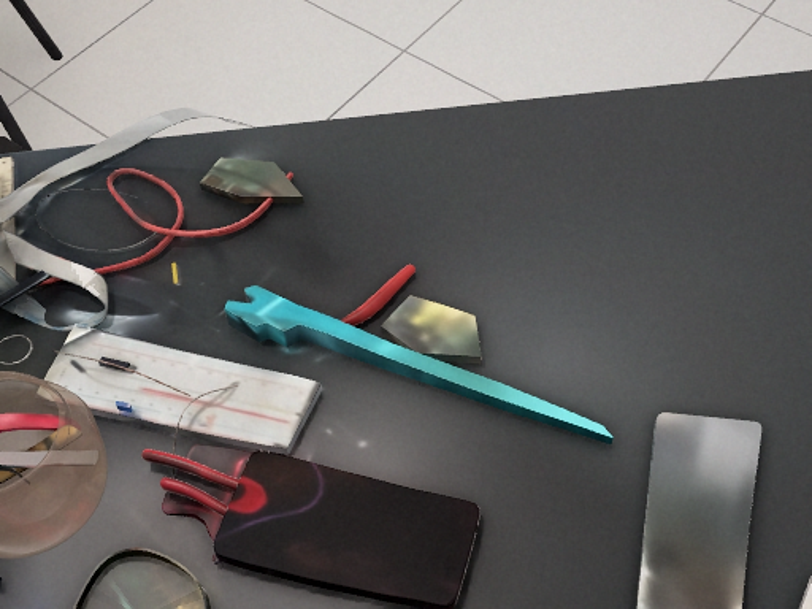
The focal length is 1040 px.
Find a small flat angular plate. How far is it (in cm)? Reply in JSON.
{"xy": [411, 329], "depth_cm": 70.3}
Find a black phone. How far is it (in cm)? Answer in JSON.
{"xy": [400, 547], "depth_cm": 61.2}
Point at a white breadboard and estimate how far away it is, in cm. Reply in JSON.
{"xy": [110, 360], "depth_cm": 68.8}
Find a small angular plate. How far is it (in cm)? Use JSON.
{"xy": [246, 183], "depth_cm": 77.9}
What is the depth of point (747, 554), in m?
0.62
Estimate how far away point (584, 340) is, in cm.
70.6
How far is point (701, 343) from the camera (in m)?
0.70
